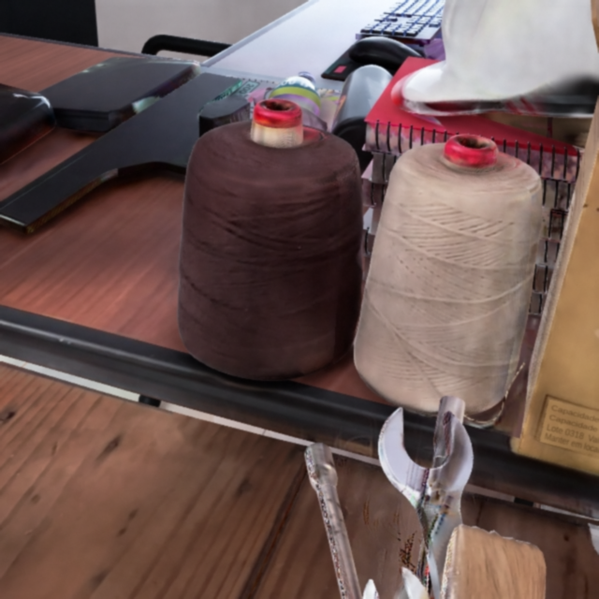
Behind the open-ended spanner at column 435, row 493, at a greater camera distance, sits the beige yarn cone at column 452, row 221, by 9.5 centimeters.
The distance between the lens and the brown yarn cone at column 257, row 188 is 48.5 centimeters.
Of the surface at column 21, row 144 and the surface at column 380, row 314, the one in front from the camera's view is the surface at column 380, row 314.
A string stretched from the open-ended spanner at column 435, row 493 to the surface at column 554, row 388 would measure 14.9 centimeters.
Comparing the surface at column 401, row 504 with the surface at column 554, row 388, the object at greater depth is the surface at column 401, row 504.
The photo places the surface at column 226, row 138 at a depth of 52.2 centimeters.
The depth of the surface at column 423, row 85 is 63.7 centimeters.
